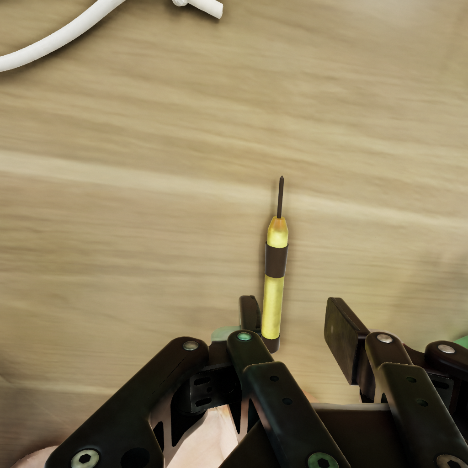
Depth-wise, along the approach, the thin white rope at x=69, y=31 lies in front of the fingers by 2.8 cm.
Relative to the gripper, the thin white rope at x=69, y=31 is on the left.
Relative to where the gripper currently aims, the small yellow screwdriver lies 0.2 cm left and 2.7 cm up.
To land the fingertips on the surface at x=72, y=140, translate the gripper 11.2 cm left, 8.2 cm up and 4.4 cm forward.
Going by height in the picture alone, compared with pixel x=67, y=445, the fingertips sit higher.
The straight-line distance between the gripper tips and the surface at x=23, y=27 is 18.8 cm.
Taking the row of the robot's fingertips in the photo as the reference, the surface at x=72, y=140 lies above it.
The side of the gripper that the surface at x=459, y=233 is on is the right.
